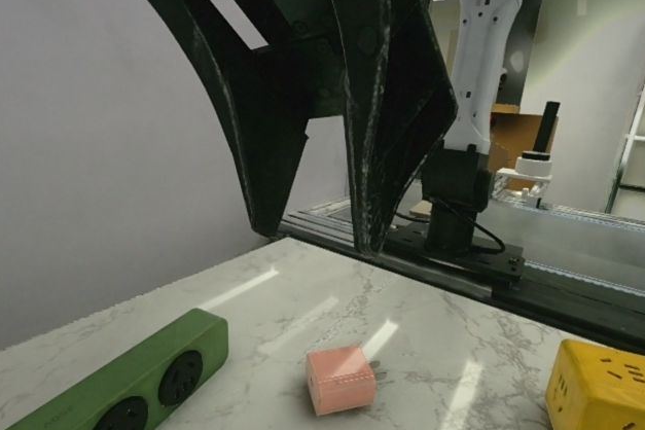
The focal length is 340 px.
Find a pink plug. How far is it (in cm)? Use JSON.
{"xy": [354, 378], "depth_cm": 24.3}
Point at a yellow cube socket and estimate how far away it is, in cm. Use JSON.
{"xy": [610, 406], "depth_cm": 19.6}
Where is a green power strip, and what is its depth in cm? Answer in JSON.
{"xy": [179, 351], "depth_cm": 23.1}
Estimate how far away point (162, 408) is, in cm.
22.5
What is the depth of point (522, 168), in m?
1.07
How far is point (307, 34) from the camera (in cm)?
15.0
